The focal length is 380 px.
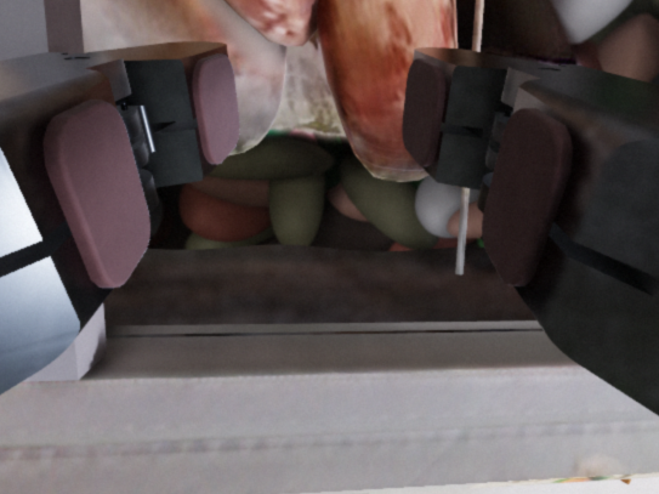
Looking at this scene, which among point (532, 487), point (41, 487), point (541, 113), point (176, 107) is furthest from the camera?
point (532, 487)

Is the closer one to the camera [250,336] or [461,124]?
[461,124]

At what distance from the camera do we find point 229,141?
12.8cm

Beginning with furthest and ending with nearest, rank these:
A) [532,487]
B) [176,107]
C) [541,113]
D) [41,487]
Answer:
1. [532,487]
2. [41,487]
3. [176,107]
4. [541,113]

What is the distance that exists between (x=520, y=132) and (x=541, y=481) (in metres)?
0.191

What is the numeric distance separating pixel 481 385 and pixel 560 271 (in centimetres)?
12.8

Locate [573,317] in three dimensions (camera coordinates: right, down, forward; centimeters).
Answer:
(3.7, 1.1, 5.8)

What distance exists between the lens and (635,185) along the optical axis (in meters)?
0.046

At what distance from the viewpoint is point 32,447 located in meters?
0.159

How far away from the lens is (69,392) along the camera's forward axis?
15.6 cm

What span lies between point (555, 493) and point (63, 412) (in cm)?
153.5

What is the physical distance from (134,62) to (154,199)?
33 mm

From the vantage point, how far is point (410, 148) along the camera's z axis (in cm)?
12.9

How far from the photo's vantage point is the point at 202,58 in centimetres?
10.8

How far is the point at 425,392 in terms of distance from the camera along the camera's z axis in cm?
16.7

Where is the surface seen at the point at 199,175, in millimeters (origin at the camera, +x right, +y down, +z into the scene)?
(-38, -21, 113)

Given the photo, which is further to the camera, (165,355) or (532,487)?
(532,487)

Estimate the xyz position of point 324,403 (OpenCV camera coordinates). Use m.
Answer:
(-0.002, 0.066, 0.165)

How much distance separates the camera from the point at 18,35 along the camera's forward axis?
0.127 meters

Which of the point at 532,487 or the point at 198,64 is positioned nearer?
the point at 198,64

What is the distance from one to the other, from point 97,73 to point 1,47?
3.68 inches

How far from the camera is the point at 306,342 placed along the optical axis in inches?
7.42
